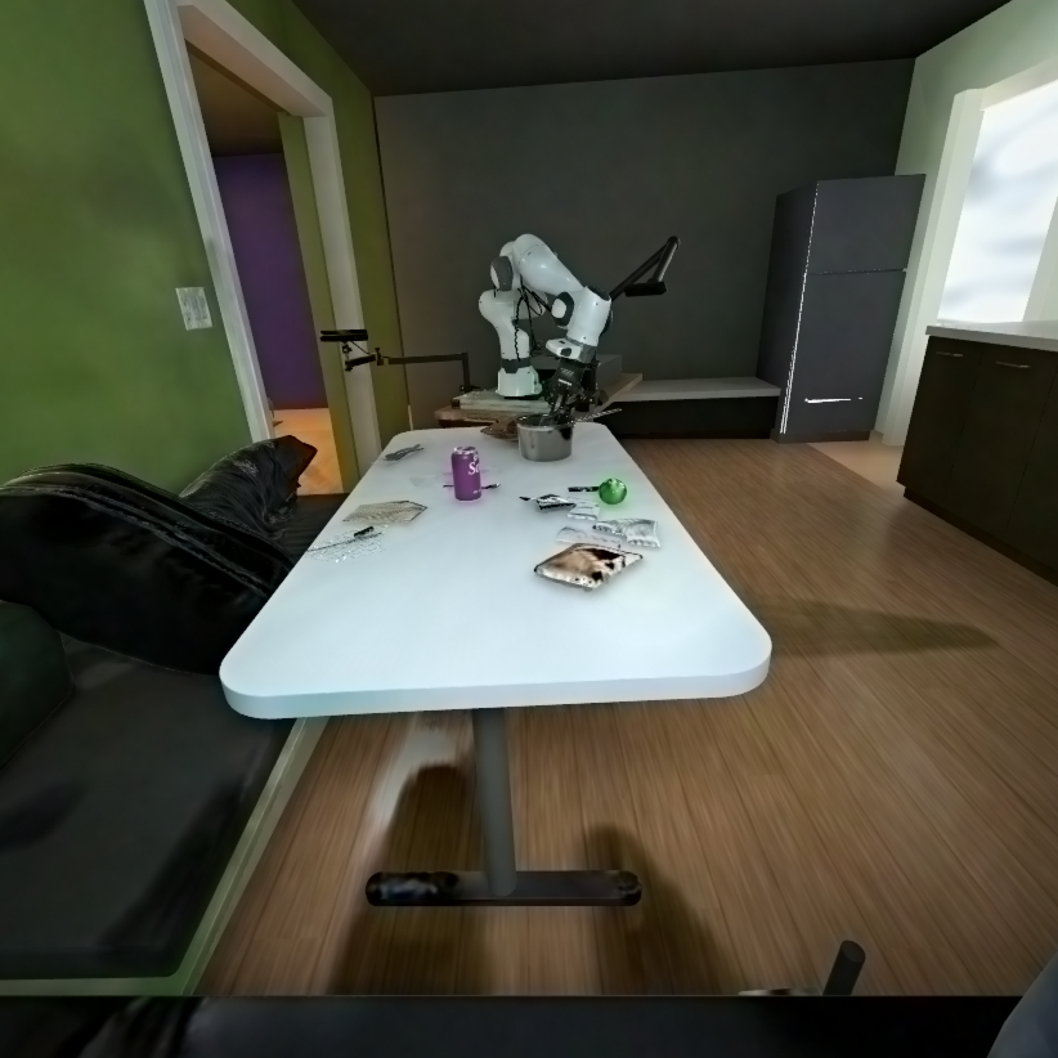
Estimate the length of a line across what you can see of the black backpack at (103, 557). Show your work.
Real size ~ 32.3 cm
Edge pixels: (69, 636), (138, 479)
Size in pixels = sqrt((138 - 69)**2 + (636 - 479)**2) = 171 px
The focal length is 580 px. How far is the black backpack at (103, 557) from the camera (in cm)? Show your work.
Depth = focal length * real size / size in pixels = 580 * 32.3 / 171 = 109.6 cm
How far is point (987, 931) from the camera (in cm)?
114.0
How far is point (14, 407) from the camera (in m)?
1.193
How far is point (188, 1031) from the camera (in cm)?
59.8
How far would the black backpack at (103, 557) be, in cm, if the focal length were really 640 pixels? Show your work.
Depth = focal length * real size / size in pixels = 640 * 32.3 / 171 = 120.9 cm
